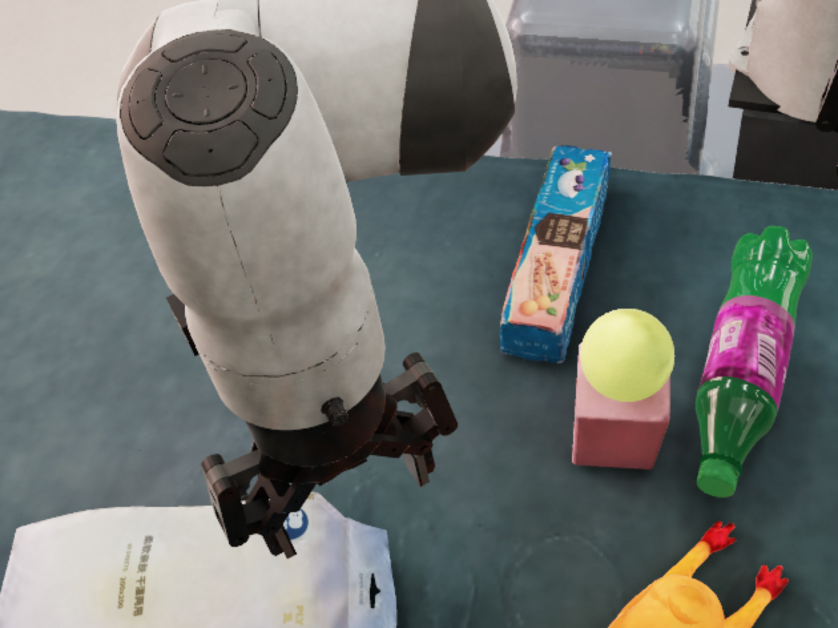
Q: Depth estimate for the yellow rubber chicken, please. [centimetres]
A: 69.8
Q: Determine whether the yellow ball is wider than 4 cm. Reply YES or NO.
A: YES.
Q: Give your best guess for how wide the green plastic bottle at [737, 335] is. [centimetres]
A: 6.1
